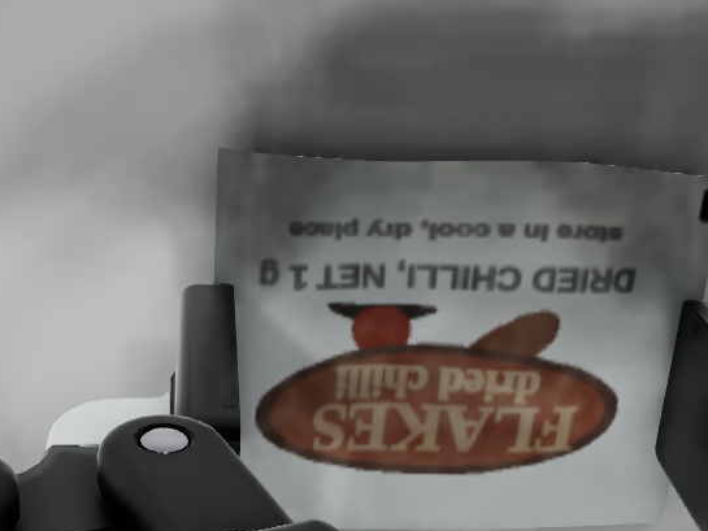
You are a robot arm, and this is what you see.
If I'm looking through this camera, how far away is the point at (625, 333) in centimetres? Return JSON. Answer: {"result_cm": 16.7}
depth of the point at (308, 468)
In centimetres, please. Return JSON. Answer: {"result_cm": 17.0}
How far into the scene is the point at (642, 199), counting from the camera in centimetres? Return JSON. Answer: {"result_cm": 16.1}
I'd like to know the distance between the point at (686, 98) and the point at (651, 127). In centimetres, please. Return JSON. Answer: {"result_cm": 0.6}
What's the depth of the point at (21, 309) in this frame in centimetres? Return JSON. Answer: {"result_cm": 17.6}
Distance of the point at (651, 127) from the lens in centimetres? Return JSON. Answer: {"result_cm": 17.5}
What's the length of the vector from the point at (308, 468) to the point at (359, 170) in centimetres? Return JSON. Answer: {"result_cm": 4.0}
